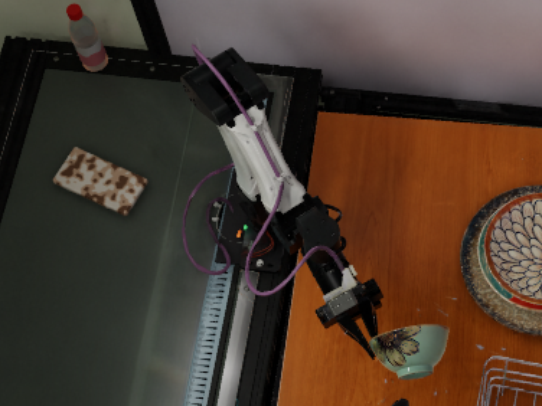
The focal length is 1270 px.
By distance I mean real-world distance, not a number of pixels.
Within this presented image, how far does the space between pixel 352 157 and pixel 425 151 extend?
5.16 inches

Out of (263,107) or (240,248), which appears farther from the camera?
(240,248)

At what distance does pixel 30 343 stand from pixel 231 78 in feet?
1.992

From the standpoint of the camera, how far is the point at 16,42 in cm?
242.7

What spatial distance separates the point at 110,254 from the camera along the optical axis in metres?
2.221

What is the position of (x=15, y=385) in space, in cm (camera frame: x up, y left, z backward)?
(-30.4, 42.5, -213.4)

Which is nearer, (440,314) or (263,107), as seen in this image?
(263,107)

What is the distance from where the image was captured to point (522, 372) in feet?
6.725

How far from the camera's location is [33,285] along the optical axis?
2209mm

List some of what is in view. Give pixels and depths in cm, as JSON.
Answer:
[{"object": "mottled rectangular slab", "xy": [94, 177], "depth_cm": 227.3}, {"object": "water bottle", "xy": [90, 55], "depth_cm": 232.6}, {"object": "white floral patterned plate", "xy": [521, 235], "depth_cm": 211.5}, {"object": "light green bowl", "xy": [395, 349], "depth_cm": 183.3}]

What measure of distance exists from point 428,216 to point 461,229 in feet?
0.203

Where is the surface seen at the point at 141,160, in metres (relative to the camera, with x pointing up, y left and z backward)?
(0.076, 0.231, -2.295)

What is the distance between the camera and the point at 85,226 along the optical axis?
2249 millimetres

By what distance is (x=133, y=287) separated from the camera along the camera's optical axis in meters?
2.189

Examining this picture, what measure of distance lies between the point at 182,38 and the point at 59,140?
290 millimetres

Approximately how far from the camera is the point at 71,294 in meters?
2.195

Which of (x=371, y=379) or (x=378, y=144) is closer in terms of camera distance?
(x=371, y=379)

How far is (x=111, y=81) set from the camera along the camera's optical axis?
2.374 meters
